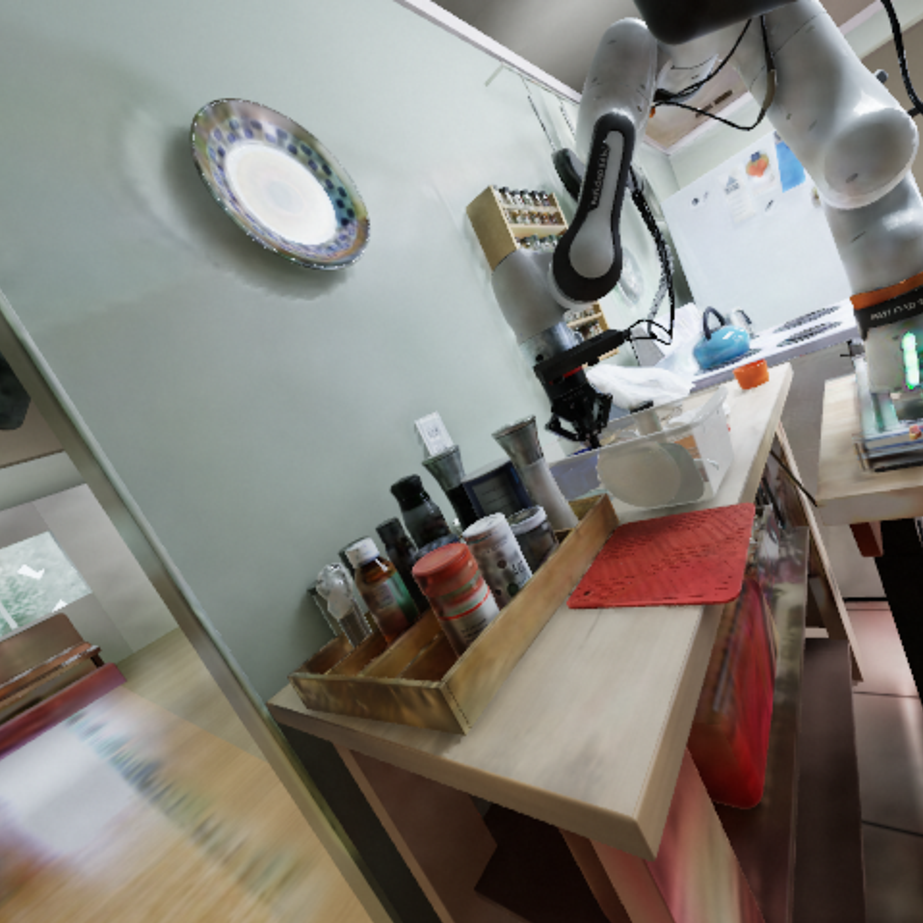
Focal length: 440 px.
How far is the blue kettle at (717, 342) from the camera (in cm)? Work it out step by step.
True span ~ 16.9 cm
Edges: (699, 336), (747, 352)
Apparent span = sqrt((747 - 699)**2 + (352 - 336)**2) = 51 px
Distance from the camera = focal length * true span / apparent span = 440 * 16.9 / 51 = 145.8 cm
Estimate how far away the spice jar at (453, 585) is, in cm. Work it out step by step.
True span ~ 9.6 cm
Edges: (433, 549), (480, 633)
Apparent span = sqrt((480 - 433)**2 + (633 - 549)**2) = 96 px
Distance from the camera = focal length * true span / apparent span = 440 * 9.6 / 96 = 44.0 cm
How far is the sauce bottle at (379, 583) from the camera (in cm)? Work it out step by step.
True span ~ 11.3 cm
Edges: (357, 543), (404, 630)
Apparent span = sqrt((404 - 357)**2 + (630 - 543)**2) = 99 px
Distance from the camera = focal length * true span / apparent span = 440 * 11.3 / 99 = 50.2 cm
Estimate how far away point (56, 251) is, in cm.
53.4
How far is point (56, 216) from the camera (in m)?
0.542
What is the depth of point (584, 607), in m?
0.461
